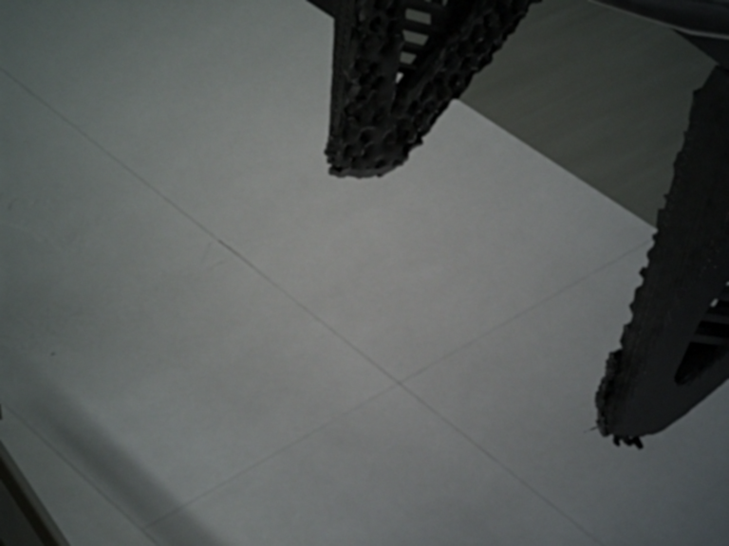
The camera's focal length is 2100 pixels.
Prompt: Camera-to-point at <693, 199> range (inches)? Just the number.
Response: 13.9

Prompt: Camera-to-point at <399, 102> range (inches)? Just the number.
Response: 17.7

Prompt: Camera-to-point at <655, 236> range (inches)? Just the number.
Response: 14.4

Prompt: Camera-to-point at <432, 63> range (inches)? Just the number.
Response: 17.7

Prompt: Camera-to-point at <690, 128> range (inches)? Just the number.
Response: 13.8

